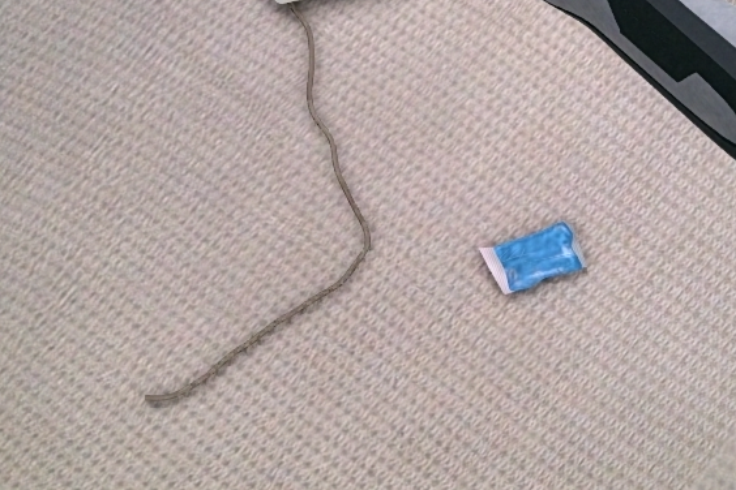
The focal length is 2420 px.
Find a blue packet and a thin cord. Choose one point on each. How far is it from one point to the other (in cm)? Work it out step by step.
Blue packet: at (560, 243), depth ≈ 170.5 cm
Thin cord: at (317, 296), depth ≈ 169.9 cm
Offset across the image ≈ 17.5 cm
Depth offset = 170.5 − 169.9 = 0.6 cm
Total distance = √(offset across the image² + depth offset²) = √(17.5² + 0.6²) = 17.5 cm
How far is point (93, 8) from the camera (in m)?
1.805
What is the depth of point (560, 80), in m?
1.771
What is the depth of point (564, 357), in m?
1.683
